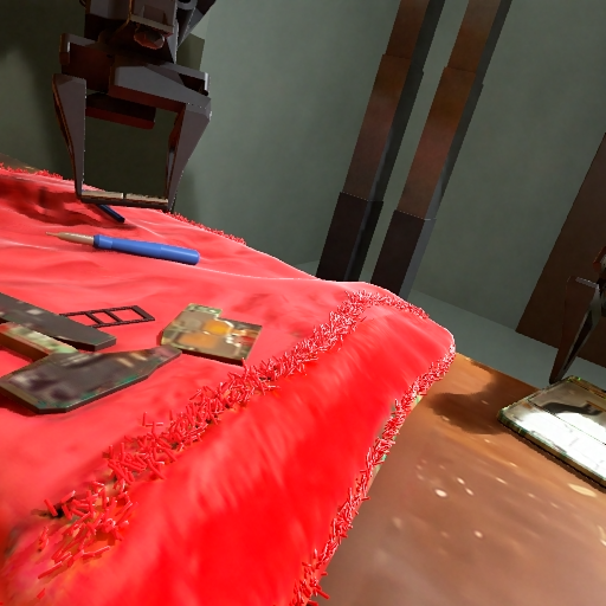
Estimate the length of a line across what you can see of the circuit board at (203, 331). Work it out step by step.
True size ≈ 4.1 cm
Edge pixels: (169, 323), (254, 344)
Size in pixels = √((254 − 169)² + (344 − 323)²) = 88 px
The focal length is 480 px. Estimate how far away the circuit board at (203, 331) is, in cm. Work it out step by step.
Distance from the camera = focal length × true size ÷ size in pixels = 480 × 4.1 ÷ 88 = 22.4 cm
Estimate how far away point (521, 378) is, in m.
1.958
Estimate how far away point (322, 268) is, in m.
0.810
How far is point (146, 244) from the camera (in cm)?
32.8
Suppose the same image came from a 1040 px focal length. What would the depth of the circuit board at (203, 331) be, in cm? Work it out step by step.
Distance from the camera = focal length × true size ÷ size in pixels = 1040 × 4.1 ÷ 88 = 48.5 cm
